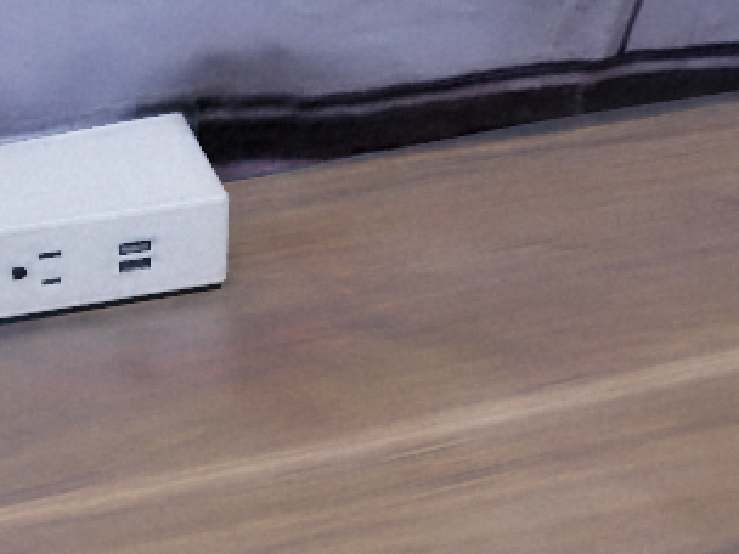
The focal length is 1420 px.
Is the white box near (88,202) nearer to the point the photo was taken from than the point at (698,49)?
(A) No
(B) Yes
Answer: (B)
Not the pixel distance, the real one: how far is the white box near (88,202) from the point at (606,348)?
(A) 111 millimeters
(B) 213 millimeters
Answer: (B)
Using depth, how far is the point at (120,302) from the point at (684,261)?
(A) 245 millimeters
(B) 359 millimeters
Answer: (A)
